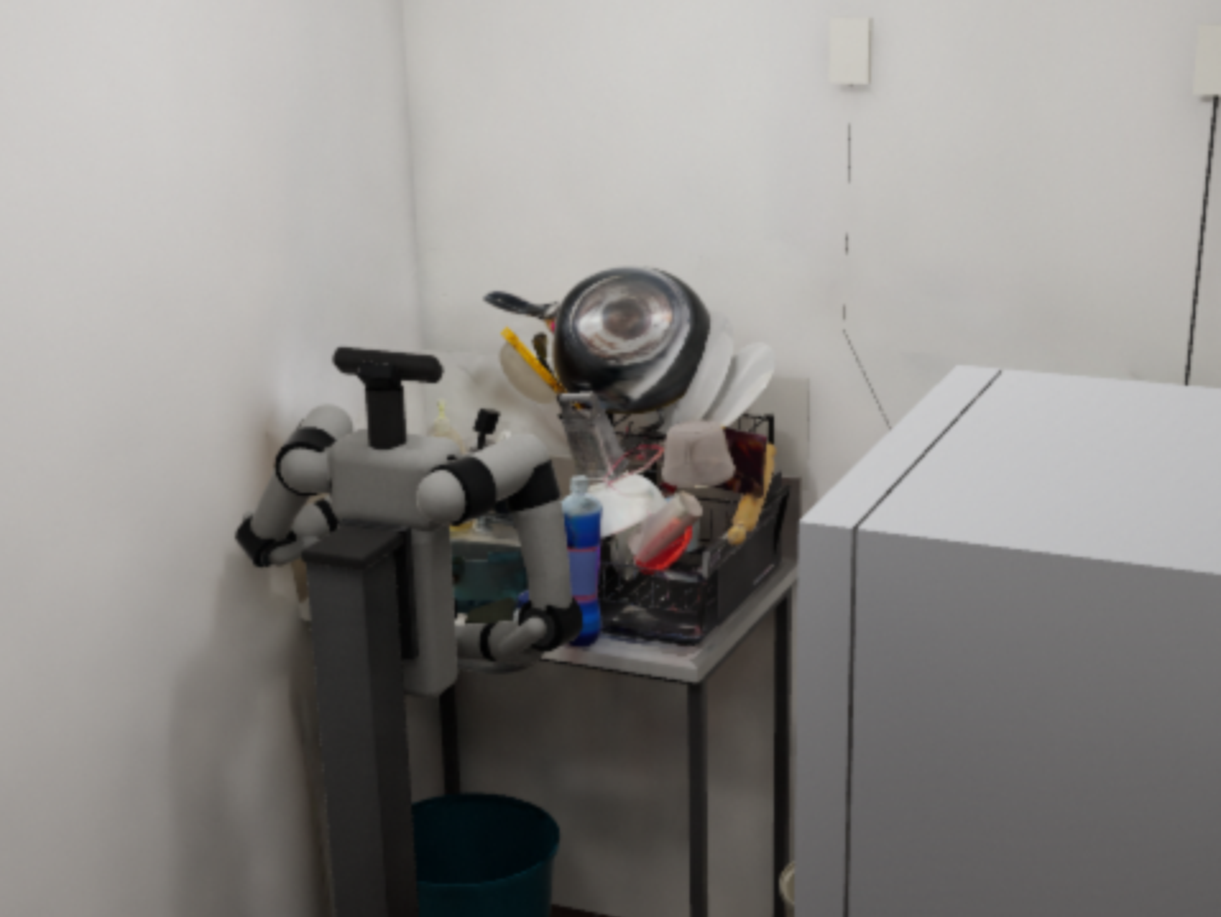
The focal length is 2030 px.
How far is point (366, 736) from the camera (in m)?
3.129
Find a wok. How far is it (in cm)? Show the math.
Position in the image: (606, 328)
Opposite edges: (590, 276), (617, 413)
Apparent size = sqrt((617 - 590)^2 + (413 - 276)^2) = 140 px
Physical size: about 26.4 cm
Distance from the camera = focal length * physical size / apparent size = 2030 * 26.4 / 140 = 382.8 cm
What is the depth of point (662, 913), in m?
4.313
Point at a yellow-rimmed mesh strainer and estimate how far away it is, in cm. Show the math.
Position in the image: (517, 374)
Opposite edges: (503, 347), (551, 402)
Apparent size = sqrt((551 - 503)^2 + (402 - 347)^2) = 73 px
Physical size: about 13.3 cm
Distance from the camera = focal length * physical size / apparent size = 2030 * 13.3 / 73 = 369.8 cm
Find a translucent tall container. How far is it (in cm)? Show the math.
Position in the image: (662, 530)
Opposite edges: (633, 551), (696, 501)
Apparent size = sqrt((696 - 633)^2 + (551 - 501)^2) = 80 px
Physical size: about 14.3 cm
Distance from the camera = focal length * physical size / apparent size = 2030 * 14.3 / 80 = 362.9 cm
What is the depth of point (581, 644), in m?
3.522
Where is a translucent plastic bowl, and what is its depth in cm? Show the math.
Position in the image: (698, 463)
Opposite edges: (664, 454), (729, 454)
Apparent size = 729 - 664 = 65 px
Physical size: about 11.4 cm
Distance from the camera = focal length * physical size / apparent size = 2030 * 11.4 / 65 = 356.0 cm
